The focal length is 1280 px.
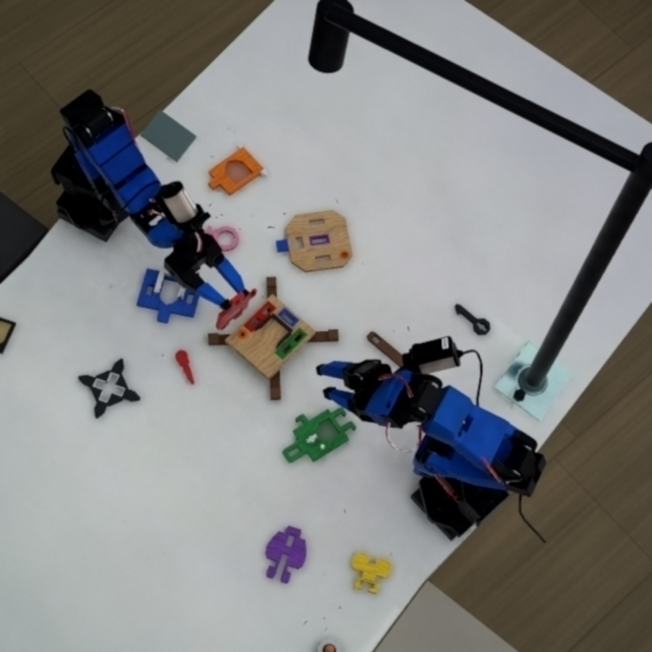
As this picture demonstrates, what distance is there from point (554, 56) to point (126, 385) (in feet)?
4.941

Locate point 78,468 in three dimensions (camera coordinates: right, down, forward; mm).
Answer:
(-320, 184, 1658)

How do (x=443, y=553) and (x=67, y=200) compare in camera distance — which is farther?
(x=67, y=200)

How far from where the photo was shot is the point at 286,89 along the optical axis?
189.2cm

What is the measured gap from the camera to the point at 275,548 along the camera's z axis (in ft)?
5.314

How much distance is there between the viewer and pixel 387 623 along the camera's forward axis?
5.236ft

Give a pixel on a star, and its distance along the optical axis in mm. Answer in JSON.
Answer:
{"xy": [100, 402], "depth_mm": 1686}

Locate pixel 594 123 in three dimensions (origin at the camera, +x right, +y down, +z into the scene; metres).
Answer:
(0.396, -0.298, 1.889)

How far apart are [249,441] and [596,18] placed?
160.0 centimetres

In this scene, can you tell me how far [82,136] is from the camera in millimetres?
1551

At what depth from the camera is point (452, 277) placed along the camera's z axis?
178.4 centimetres

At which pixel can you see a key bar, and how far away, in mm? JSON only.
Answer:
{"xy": [395, 355], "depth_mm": 1728}

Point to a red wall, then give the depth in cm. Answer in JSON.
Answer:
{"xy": [237, 309], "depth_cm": 165.5}

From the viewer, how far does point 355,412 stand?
1.526 meters

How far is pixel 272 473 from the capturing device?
166.5 centimetres

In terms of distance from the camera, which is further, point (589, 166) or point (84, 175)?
point (589, 166)

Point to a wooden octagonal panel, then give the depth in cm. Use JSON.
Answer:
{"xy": [332, 221], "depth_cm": 180.2}

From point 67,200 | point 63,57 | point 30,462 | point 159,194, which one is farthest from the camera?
point 63,57

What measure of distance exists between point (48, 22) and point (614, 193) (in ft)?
4.819

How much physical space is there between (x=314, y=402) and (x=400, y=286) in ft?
0.686

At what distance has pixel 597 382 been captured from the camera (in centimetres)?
251.6
